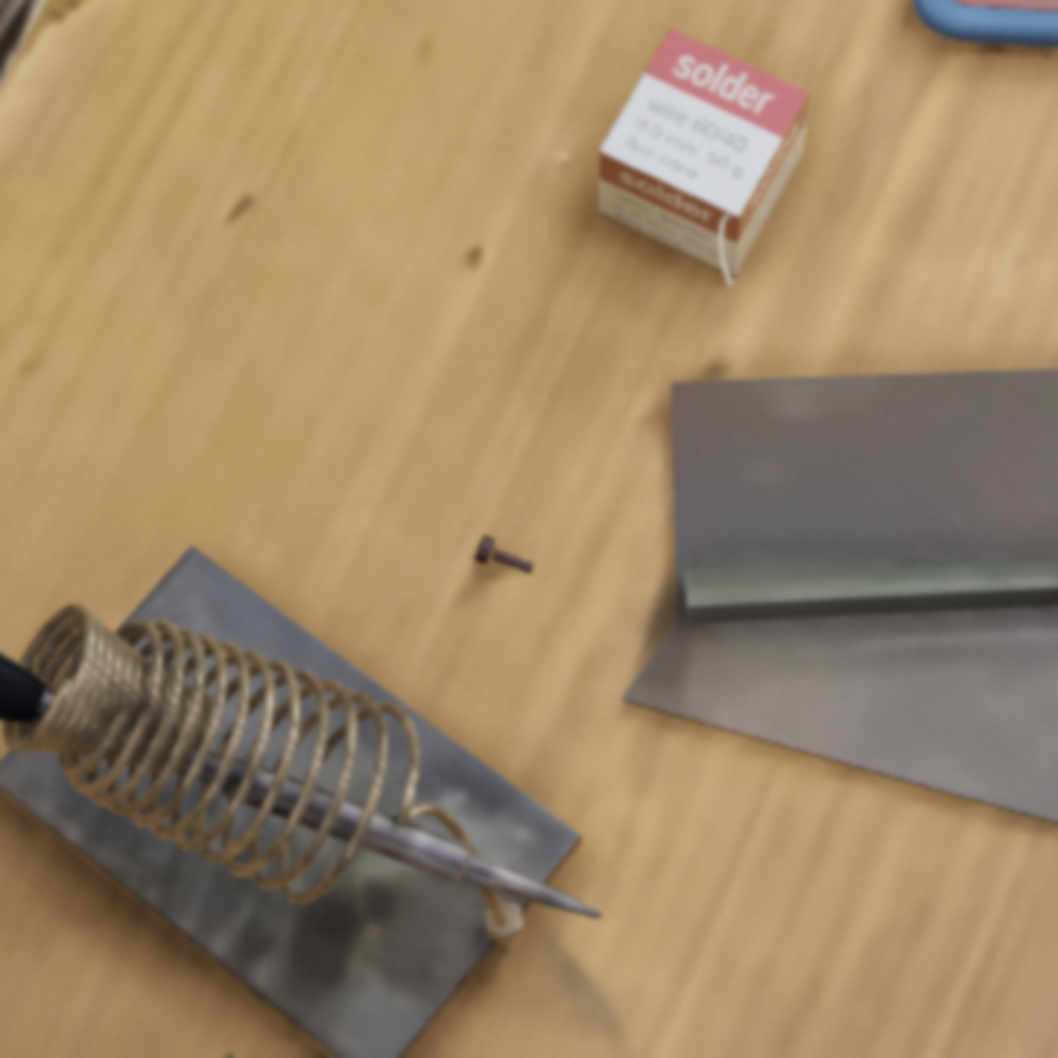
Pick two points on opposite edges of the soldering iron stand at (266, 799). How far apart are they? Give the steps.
Real span ≈ 6.9 cm
Opposite edges: (170, 928), (363, 672)
Span in the image = √((363 - 170)² + (928 - 672)²) = 321 px
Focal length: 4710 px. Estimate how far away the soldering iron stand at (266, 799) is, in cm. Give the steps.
Distance from the camera = focal length · real span / span in the image = 4710 · 6.9 / 321 = 101.2 cm
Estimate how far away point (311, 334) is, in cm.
106.4
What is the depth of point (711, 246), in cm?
106.1
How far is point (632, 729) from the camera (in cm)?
102.4
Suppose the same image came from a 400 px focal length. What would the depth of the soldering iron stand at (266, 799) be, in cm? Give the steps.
Distance from the camera = focal length · real span / span in the image = 400 · 6.9 / 321 = 8.6 cm
